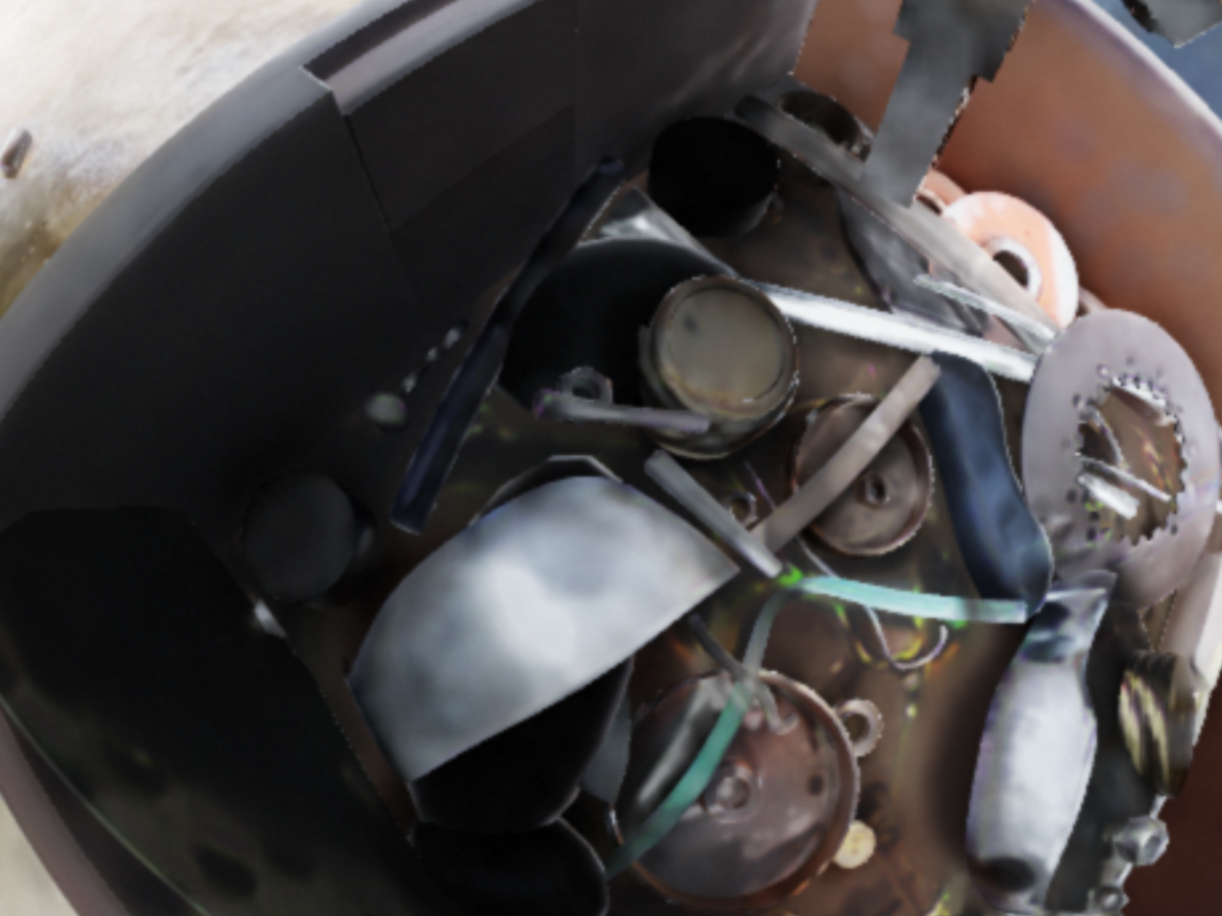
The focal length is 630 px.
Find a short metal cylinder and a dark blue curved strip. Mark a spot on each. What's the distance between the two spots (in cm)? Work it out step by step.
Short metal cylinder: pixel (698, 339), depth ≈ 14.2 cm
Dark blue curved strip: pixel (962, 408), depth ≈ 16.1 cm
Offset across the image ≈ 7.6 cm
Depth offset = 16.1 − 14.2 = 1.9 cm
Straight-line distance = √(offset across the image² + depth offset²) = √(7.6² + 1.9²) = 7.8 cm
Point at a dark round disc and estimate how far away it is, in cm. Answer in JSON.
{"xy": [326, 552], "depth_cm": 12.4}
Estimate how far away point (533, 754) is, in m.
0.107
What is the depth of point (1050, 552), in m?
0.154
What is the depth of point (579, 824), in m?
0.130
